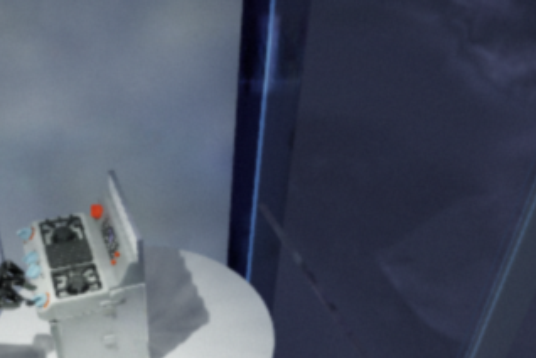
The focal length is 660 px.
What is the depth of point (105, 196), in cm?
201.8
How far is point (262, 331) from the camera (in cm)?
226.7
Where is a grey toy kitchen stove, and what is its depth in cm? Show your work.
Location: (107, 292)
Opposite edges: (35, 305), (144, 262)
Size in the image = sqrt((144 - 35)^2 + (305 - 262)^2) = 117 px
Physical size: about 30.5 cm
Distance from the camera = focal length * physical size / size in the image = 660 * 30.5 / 117 = 172.1 cm
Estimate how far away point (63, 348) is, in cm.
187.6
